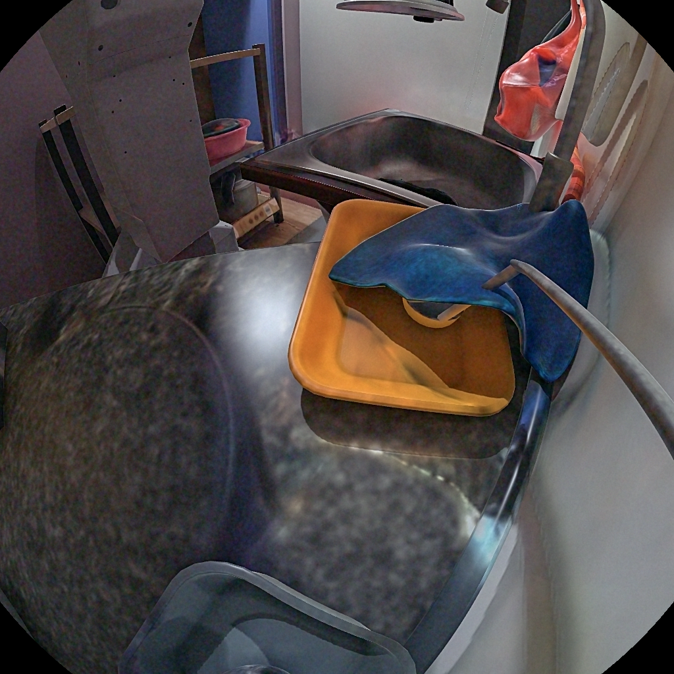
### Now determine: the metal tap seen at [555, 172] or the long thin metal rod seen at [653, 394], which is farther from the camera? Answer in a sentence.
The metal tap is more distant.

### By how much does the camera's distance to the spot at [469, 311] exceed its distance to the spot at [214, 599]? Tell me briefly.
9.5 centimetres farther.

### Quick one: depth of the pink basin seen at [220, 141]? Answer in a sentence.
I'd say 90.9 centimetres.

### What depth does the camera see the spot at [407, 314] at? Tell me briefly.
19.4 centimetres.

